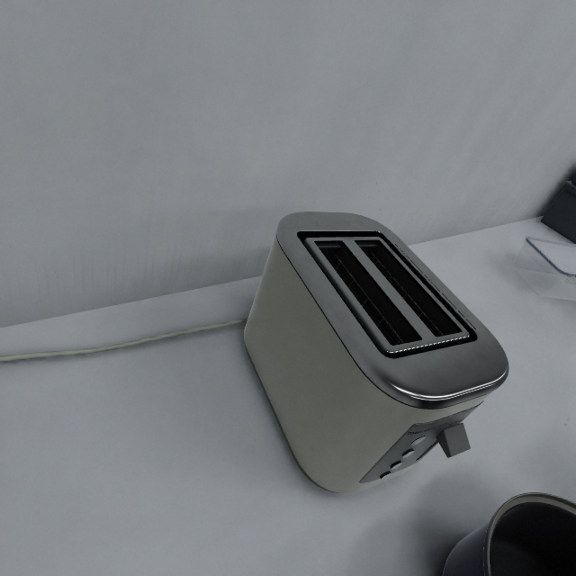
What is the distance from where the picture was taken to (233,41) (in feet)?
1.19

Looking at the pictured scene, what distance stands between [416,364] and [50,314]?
399 mm

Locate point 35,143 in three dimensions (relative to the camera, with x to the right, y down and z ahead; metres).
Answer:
(-0.210, -0.120, 0.330)

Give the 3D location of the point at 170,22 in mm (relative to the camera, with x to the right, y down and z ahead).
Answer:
(-96, -218, 326)

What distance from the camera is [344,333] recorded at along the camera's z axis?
0.31 meters

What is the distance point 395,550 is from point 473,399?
0.573 feet

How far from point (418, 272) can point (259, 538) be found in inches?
11.51

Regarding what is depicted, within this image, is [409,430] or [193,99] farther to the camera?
[193,99]

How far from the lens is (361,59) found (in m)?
0.46

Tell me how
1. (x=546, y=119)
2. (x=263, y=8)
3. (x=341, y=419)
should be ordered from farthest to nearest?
(x=546, y=119), (x=263, y=8), (x=341, y=419)

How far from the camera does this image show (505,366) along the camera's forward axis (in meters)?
0.34

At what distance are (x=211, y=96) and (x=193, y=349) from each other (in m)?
0.28

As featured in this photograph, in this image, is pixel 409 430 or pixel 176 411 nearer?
pixel 409 430

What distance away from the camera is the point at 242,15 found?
35.3 cm

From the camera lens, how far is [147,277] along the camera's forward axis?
497 millimetres

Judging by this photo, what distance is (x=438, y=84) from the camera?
561 millimetres

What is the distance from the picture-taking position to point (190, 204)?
0.46 m
